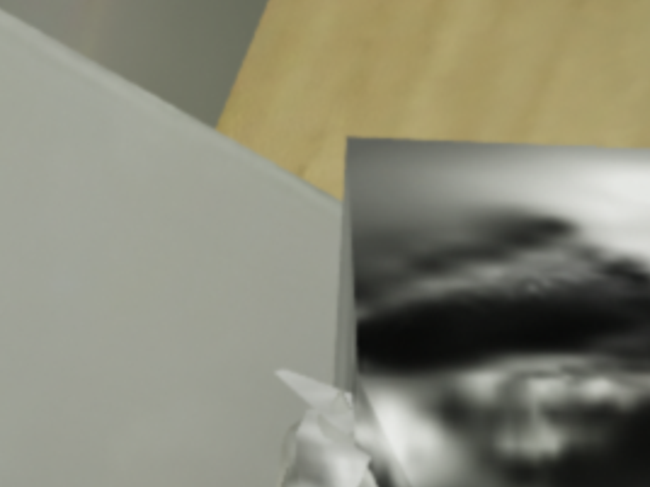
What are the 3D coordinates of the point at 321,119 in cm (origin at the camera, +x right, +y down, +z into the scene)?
(-0.2, -8.5, 103.8)

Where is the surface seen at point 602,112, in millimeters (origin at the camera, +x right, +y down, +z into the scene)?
(167, -79, 901)

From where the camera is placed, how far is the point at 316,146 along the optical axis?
3.390 feet

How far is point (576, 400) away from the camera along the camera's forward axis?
150mm

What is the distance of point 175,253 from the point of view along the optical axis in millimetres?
443

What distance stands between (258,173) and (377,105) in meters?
0.557

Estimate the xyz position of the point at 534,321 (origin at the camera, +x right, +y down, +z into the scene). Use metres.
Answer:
(0.023, 0.008, 0.163)

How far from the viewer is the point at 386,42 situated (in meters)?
1.024

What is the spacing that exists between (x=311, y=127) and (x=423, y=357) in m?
0.892

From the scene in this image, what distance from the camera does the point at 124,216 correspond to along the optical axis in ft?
1.397

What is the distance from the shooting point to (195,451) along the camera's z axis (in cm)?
46.5

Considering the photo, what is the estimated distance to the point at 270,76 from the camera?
1.082 m

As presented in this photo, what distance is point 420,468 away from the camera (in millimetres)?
147

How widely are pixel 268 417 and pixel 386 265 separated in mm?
319

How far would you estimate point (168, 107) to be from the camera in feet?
1.410
